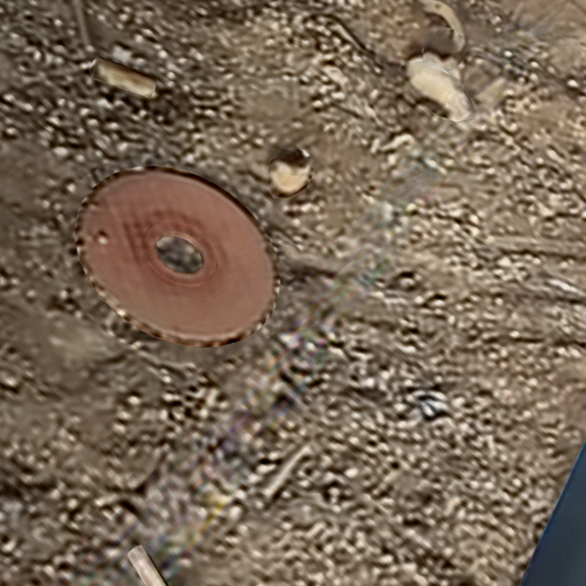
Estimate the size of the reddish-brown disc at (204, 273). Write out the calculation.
Real size ≈ 6.8 cm
Edges: (84, 198), (271, 315)
Size in pixels = √((271 − 84)² + (315 − 198)²) = 221 px
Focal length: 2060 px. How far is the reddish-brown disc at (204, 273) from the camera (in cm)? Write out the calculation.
Depth = focal length × real size / size in pixels = 2060 × 6.8 / 221 = 63.4 cm
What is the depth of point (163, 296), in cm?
62.5
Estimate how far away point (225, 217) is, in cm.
65.4
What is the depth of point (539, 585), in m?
0.60
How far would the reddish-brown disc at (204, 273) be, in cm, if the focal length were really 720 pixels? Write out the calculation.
Depth = focal length × real size / size in pixels = 720 × 6.8 / 221 = 22.2 cm
